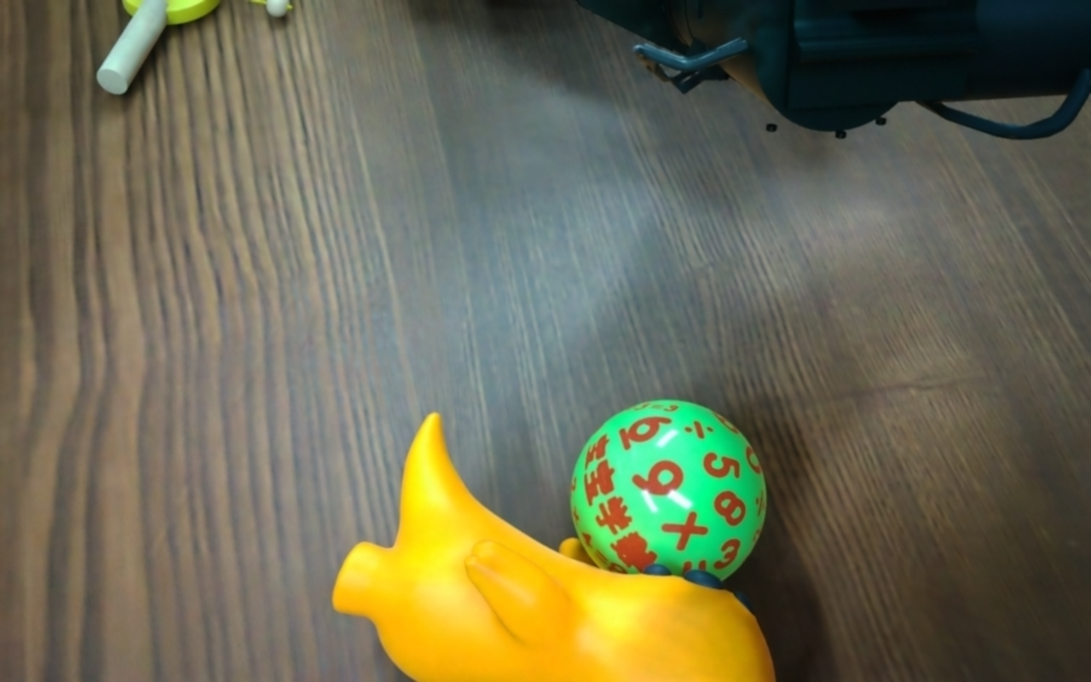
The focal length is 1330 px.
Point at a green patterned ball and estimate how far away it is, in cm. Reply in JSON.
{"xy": [641, 503], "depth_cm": 42.3}
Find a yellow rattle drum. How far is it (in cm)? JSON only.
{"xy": [147, 19], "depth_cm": 64.0}
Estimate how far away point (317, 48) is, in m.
0.650
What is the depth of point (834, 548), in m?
0.480
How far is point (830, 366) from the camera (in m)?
0.531
